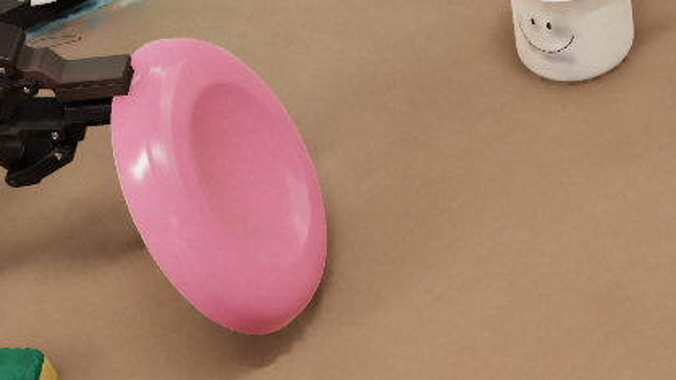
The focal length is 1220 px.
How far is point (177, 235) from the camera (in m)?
0.700
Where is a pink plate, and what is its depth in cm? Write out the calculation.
Position in the image: (181, 190)
Opposite edges: (155, 40), (283, 326)
Apparent size = √((283 − 155)² + (326 − 40)²) = 313 px
True size ≈ 19.2 cm
Depth = focal length × true size ÷ apparent size = 1220 × 19.2 ÷ 313 = 74.8 cm
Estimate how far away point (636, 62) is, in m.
0.901
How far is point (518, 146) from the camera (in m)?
0.876
